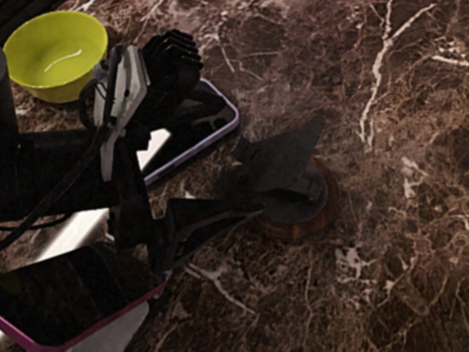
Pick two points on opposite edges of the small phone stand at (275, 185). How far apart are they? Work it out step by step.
True size ≈ 11.3 cm
Opposite edges: (216, 194), (336, 177)
Apparent size = √((336 − 216)² + (194 − 177)²) = 121 px
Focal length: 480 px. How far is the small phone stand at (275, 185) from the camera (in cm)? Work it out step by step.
Distance from the camera = focal length × true size / apparent size = 480 × 11.3 / 121 = 44.8 cm
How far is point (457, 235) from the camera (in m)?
0.414
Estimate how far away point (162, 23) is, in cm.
59.0
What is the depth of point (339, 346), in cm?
37.2
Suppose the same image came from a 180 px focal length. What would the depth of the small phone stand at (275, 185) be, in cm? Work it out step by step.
Distance from the camera = focal length × true size / apparent size = 180 × 11.3 / 121 = 16.8 cm
